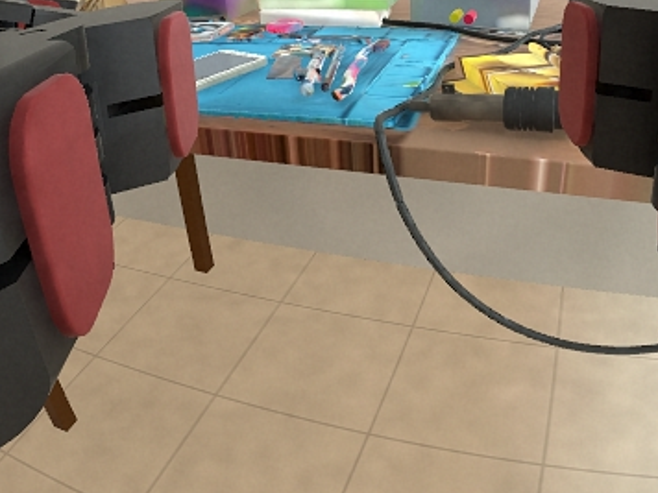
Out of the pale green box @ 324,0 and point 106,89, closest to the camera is point 106,89.
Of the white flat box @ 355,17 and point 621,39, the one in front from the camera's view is point 621,39.
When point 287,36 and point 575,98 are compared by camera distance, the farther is point 287,36.
